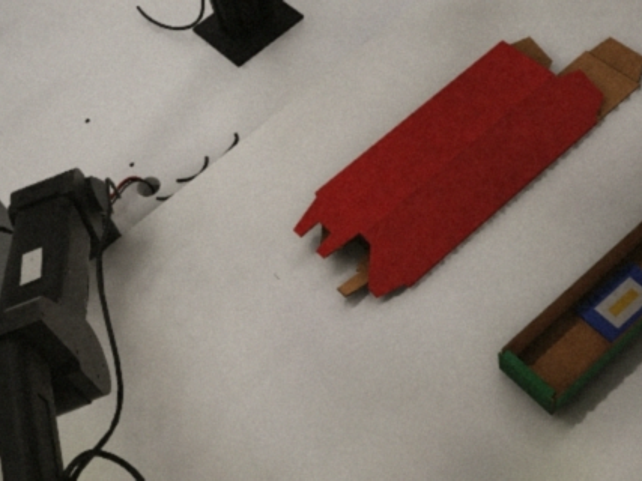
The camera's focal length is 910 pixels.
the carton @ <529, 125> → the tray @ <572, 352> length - 23 cm
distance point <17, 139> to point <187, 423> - 43 cm
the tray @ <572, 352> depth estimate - 76 cm
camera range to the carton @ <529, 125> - 86 cm
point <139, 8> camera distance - 110 cm
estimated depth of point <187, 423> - 79 cm
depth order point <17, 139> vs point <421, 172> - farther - point <17, 139>
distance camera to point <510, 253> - 82 cm
